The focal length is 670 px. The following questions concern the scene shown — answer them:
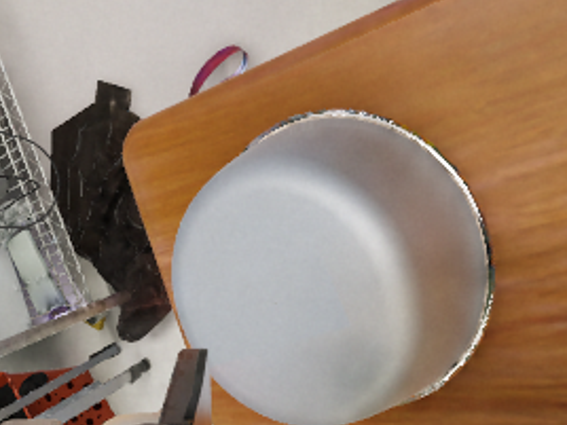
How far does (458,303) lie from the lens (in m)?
0.214

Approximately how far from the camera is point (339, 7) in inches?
41.24

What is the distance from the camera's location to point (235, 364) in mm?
231

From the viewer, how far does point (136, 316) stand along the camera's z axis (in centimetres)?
133.3

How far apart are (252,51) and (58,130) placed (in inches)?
19.14

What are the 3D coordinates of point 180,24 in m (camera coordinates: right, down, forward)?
(-0.181, -0.322, 1.192)

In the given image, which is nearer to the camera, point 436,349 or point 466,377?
point 436,349

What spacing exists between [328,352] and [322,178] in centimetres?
5.5

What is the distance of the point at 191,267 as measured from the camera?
0.232 meters

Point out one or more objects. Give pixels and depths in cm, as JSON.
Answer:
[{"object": "metallic grey bowl", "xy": [352, 239], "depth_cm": 19.9}]

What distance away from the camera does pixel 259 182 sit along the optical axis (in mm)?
212

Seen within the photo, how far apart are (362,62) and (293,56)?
0.029 m

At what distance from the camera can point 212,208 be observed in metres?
0.222

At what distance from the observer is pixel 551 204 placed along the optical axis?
0.218 metres

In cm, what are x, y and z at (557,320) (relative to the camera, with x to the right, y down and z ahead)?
(9.1, 3.6, 22.3)

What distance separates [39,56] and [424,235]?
1.330 m
